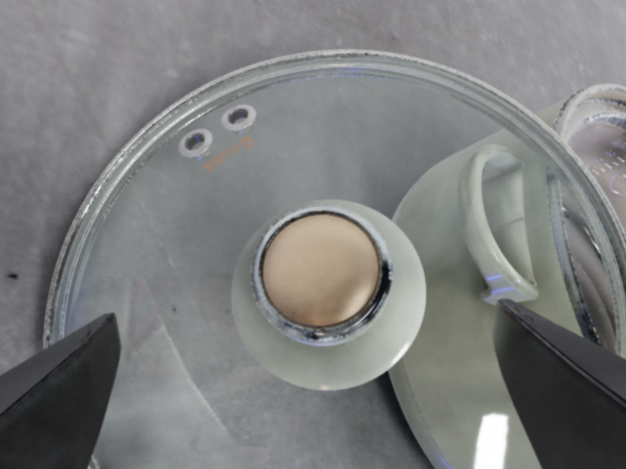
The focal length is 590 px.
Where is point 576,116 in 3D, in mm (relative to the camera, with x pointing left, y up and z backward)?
(-137, 61, -307)

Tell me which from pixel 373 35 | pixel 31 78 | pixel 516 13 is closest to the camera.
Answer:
pixel 31 78

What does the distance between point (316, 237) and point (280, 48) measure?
23.5 centimetres

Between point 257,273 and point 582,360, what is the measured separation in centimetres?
10.8

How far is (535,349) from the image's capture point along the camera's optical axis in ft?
0.369

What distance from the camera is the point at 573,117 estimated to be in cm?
30.4

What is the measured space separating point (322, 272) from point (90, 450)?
0.288ft

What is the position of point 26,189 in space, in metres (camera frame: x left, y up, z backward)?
(0.127, 0.020, -0.262)

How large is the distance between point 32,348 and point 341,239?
0.142 m

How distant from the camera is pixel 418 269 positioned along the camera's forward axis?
0.210 meters

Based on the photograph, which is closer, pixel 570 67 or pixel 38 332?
pixel 38 332

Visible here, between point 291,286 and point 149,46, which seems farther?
point 149,46

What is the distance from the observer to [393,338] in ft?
0.664

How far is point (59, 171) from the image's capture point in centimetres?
27.3

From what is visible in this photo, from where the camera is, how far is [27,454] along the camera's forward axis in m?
0.095

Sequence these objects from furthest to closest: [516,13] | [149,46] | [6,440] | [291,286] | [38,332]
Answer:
1. [516,13]
2. [149,46]
3. [38,332]
4. [291,286]
5. [6,440]

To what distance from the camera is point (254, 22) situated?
0.381m

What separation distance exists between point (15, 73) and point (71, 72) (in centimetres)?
2.6

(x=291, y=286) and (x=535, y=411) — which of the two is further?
(x=291, y=286)

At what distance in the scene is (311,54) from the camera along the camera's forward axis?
0.273 metres

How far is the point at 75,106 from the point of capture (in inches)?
11.38

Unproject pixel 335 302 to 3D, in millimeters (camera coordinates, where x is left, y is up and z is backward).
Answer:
(-7, -21, -181)

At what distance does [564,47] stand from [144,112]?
0.506 m
